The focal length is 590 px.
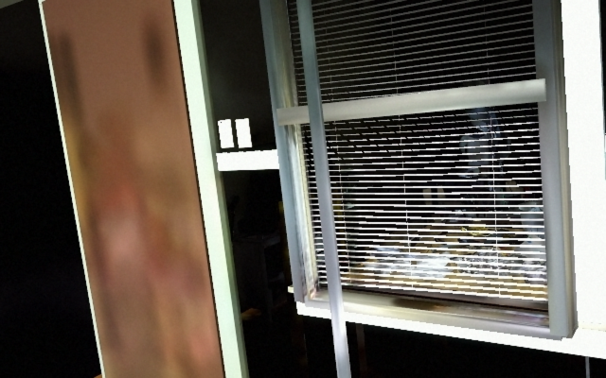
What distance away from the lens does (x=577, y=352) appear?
1.780 m

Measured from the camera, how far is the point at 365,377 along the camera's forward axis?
2.375 metres

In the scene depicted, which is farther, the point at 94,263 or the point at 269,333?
the point at 269,333

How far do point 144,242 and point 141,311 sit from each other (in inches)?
14.68

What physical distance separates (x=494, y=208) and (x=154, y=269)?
1.730 metres

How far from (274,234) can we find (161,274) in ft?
4.367

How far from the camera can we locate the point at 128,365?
3073 millimetres

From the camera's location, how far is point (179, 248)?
2.674 metres

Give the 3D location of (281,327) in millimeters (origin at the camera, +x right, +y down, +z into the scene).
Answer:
(-139, 906, 3847)

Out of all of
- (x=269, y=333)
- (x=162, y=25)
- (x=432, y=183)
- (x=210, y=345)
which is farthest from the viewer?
(x=269, y=333)

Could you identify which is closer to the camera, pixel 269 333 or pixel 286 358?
pixel 286 358

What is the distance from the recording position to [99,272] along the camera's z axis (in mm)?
3069

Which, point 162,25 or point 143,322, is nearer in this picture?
point 162,25

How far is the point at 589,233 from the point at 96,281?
2.402m

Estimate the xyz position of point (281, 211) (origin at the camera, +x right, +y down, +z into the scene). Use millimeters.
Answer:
(-95, 99, 2631)

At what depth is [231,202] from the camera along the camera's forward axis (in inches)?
157.17

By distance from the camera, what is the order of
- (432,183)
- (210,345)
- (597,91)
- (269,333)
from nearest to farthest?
1. (597,91)
2. (210,345)
3. (432,183)
4. (269,333)

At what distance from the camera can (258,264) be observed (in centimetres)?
387.0

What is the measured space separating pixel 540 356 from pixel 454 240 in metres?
0.921

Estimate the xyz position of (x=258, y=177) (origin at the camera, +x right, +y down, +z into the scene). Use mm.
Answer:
(-304, -82, 4063)

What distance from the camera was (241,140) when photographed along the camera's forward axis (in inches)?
94.59

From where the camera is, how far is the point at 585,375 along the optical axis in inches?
72.53

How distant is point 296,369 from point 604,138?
1.718 meters
